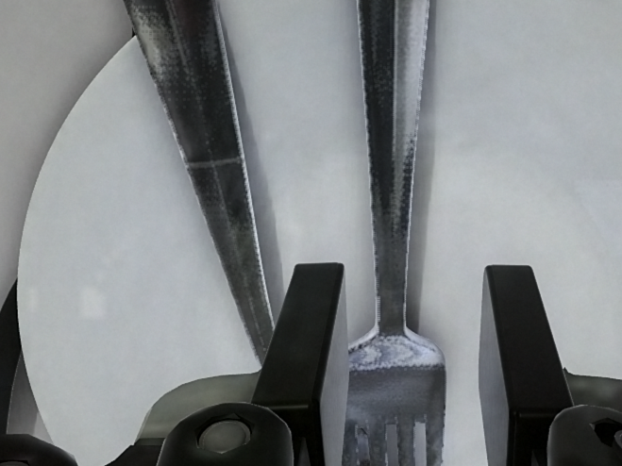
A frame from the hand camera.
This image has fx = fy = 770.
Quick one: lateral offset from the jaws to the silver spoon at column 194, row 100 (centimeters)? Reply in plain English. Probably 4.0 centimetres to the left.
What is the current distance between the fingertips and point column 234, row 28 (centimeters)? Reply in plain English. Around 7.0 centimetres, I'd say.
Give the depth of the silver spoon at column 194, row 100 relative to the camera. Answer in centimeters. Reply in plain English. Approximately 14.5 centimetres.
Looking at the wrist camera feed, what's the up/down separation between the silver spoon at column 194, row 100 and the gripper's pointing line (centimeters)? Reply in plain English. Target offset 2.4 centimetres up.
